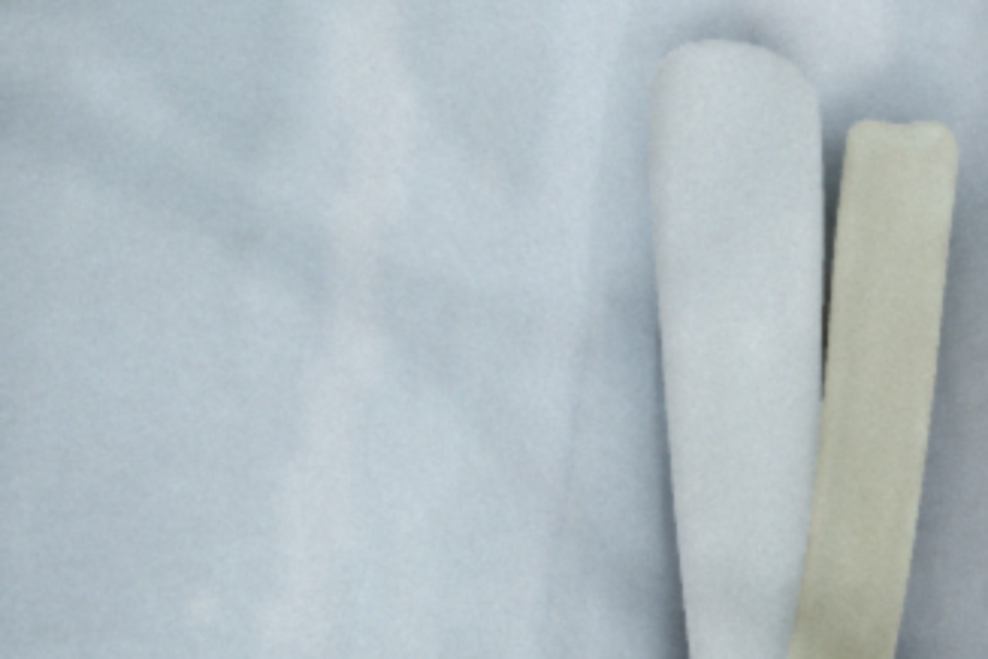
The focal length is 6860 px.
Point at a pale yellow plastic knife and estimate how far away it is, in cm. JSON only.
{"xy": [895, 182], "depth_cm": 66.5}
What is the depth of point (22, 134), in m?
0.612
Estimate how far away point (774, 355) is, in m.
0.639
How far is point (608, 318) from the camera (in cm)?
64.1
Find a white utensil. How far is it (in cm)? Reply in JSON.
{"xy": [741, 279], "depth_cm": 64.6}
